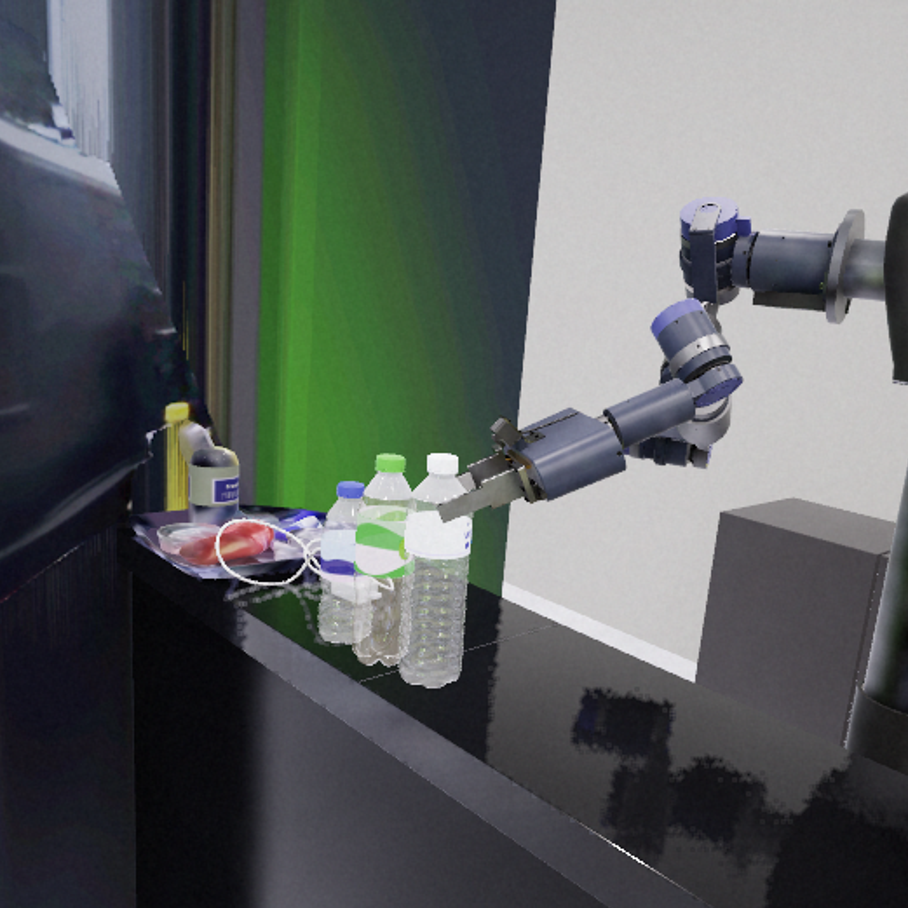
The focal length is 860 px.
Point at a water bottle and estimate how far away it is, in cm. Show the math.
Location: (443, 548)
Edges: (426, 686), (442, 474)
Size in pixels = sqrt((442 - 426)**2 + (686 - 474)**2) = 213 px
Real size ~ 21.7 cm
Distance from the camera = focal length * real size / size in pixels = 860 * 21.7 / 213 = 87.6 cm
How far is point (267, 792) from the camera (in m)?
1.103
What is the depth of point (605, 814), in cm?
70.6
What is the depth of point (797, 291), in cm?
136.8
